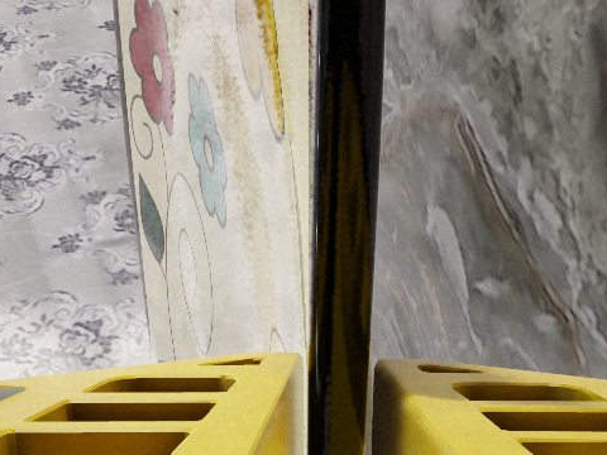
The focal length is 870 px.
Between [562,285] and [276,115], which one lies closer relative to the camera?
[276,115]

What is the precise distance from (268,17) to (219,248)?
0.352ft

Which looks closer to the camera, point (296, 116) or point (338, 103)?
point (338, 103)

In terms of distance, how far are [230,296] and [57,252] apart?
236 millimetres

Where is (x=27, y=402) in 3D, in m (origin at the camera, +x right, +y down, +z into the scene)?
(-0.019, 0.012, 0.060)

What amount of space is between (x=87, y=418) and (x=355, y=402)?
2.3 centimetres

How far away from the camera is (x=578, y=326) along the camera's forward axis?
19.6cm

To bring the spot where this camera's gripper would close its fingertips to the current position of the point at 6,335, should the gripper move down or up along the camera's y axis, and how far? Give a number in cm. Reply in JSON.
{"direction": "down", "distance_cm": 2.7}

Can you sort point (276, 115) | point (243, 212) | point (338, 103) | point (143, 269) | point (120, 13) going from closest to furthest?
1. point (338, 103)
2. point (276, 115)
3. point (243, 212)
4. point (120, 13)
5. point (143, 269)

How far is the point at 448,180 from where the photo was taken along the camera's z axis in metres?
0.235

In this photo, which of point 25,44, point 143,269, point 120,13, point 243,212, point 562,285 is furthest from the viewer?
point 25,44

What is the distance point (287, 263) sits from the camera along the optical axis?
0.402ft

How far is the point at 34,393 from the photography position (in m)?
0.064

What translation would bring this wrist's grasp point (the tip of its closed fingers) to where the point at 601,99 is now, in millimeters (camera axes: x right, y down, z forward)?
(56, -45, 76)

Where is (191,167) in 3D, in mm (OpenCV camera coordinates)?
(-28, -15, 222)

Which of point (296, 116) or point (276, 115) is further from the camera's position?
point (276, 115)

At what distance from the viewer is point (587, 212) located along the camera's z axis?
18.5 cm

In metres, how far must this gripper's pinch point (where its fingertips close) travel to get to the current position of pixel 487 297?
0.140

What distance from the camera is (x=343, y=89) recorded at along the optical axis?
62mm

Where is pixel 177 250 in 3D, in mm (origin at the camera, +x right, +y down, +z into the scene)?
(-37, 7, 260)

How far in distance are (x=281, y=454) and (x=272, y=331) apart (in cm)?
8.3

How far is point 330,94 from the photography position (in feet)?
0.203

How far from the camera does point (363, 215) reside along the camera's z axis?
0.066 meters

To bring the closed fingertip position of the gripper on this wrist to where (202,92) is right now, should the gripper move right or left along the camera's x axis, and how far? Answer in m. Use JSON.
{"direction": "left", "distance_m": 0.026}

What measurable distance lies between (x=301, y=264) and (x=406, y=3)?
0.475 ft

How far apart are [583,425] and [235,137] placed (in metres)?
0.114

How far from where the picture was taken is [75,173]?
0.453 metres
